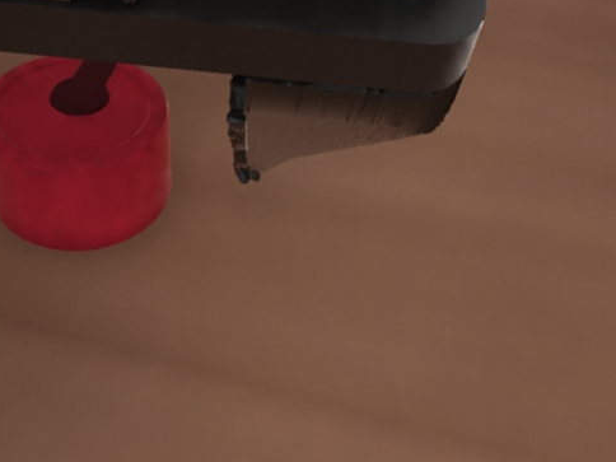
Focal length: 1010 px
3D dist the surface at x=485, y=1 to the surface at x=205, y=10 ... 0.9 inches
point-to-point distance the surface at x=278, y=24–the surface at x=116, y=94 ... 3.6 inches
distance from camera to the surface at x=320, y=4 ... 3.4 inches
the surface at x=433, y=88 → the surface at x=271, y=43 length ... 0.6 inches
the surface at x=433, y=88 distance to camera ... 3.6 inches
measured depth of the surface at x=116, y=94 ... 6.7 inches
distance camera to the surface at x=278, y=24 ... 3.3 inches
